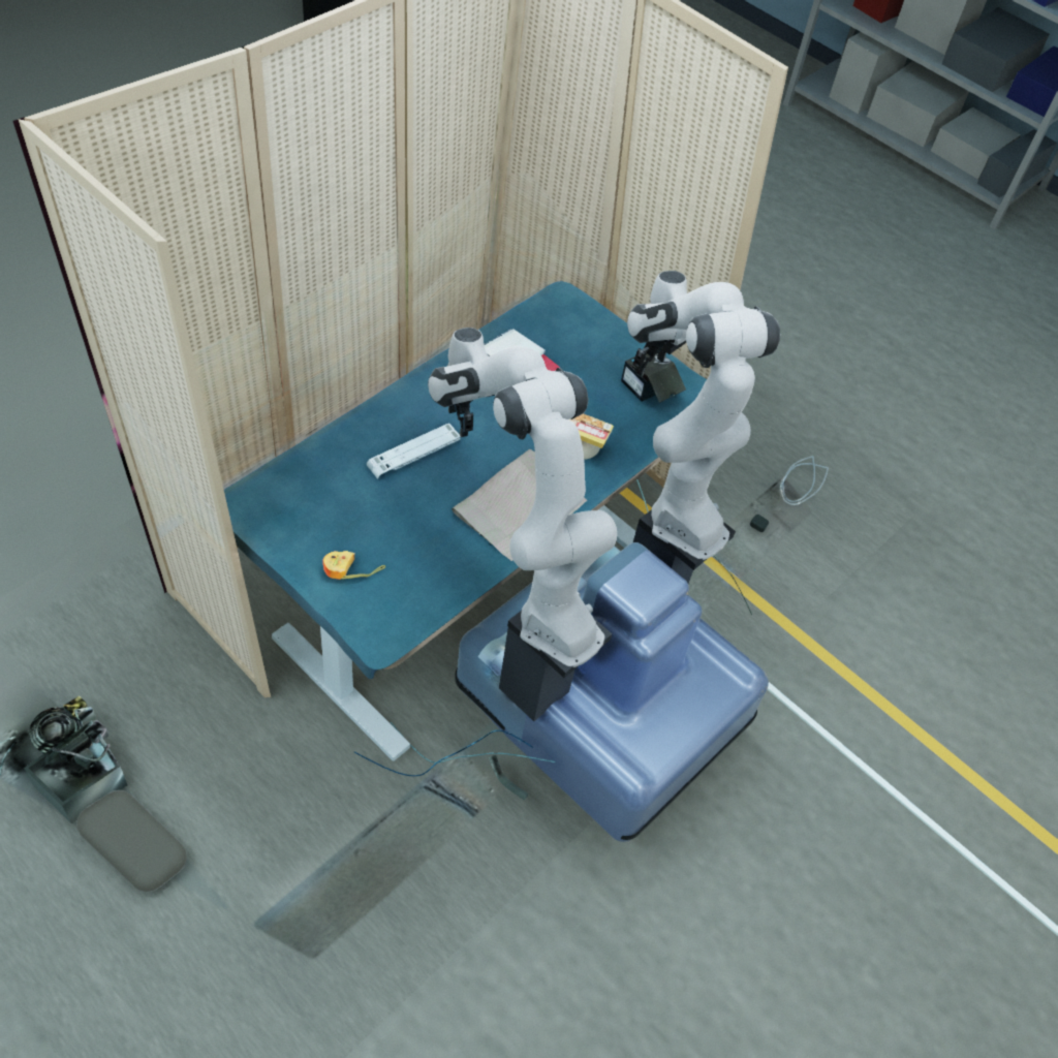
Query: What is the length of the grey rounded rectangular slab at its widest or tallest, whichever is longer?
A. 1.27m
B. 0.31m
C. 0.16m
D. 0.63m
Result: B.
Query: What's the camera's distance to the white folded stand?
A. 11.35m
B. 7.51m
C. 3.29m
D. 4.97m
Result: C.
